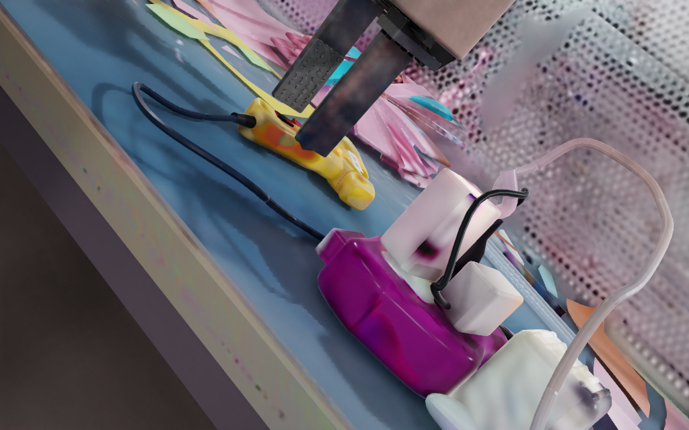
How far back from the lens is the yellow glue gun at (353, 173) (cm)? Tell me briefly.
45.7 centimeters, roughly.

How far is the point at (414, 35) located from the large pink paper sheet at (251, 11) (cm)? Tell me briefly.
48.9 centimeters

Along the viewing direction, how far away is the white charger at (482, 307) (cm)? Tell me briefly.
Roughly 29.6 centimeters.

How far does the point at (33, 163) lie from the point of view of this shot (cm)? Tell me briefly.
Roughly 31.8 centimeters.

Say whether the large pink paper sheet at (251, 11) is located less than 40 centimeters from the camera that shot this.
No

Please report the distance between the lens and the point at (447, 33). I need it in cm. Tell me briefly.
Roughly 35.2 centimeters.

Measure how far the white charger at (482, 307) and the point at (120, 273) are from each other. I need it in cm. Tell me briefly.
Best guess: 16.3 centimeters.

